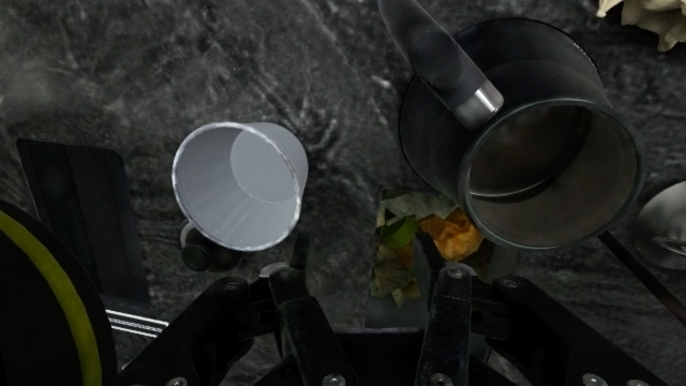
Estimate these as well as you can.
(1) How far is the black gooseneck kettle at (528, 147) from my fingertips? Use a full sentence.
Solution: The straight-line distance between the gripper tips and the black gooseneck kettle at (528, 147) is 0.189 m.
(2) Measure how far pixel (572, 302) is from the gripper's fingertips. Use a full sentence.
Solution: From the end effector fingertips to pixel (572, 302) it is 0.307 m.
(3) Robot, how far forward along the gripper's pointing direction is the translucent plastic tub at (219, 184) from your fingertips? Use a full sentence.
Solution: In the pointing direction, the distance still to close between the jaws and the translucent plastic tub is 0.184 m.
(4) The gripper needs to line up with the translucent plastic tub; what side-to-side move does that take? Use a full sentence.
Solution: The off-center distance of the translucent plastic tub from the gripper centerline is 0.136 m left.
